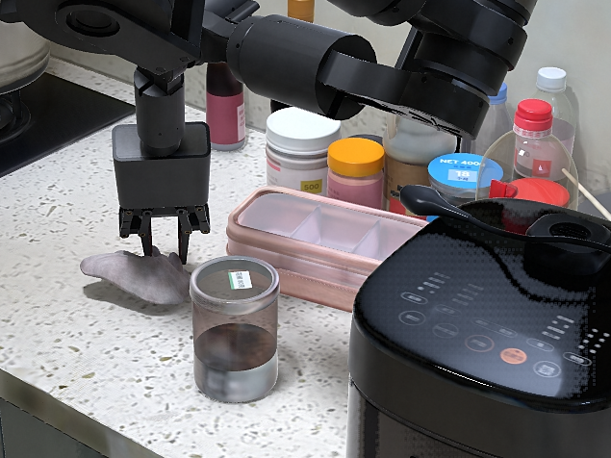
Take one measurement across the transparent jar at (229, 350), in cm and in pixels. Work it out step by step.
Physical size ≈ 8.2 cm
Edges: (193, 351), (277, 349)
Apparent size = √((277 − 193)² + (351 − 349)²) = 84 px
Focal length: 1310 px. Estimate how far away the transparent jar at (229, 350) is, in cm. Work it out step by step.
Depth = focal length × physical size / apparent size = 1310 × 8.2 / 84 = 127.9 cm
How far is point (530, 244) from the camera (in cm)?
111.4
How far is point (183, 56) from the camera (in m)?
0.743
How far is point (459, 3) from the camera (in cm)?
94.7
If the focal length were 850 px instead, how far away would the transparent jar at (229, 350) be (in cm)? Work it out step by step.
Depth = focal length × physical size / apparent size = 850 × 8.2 / 84 = 83.0 cm
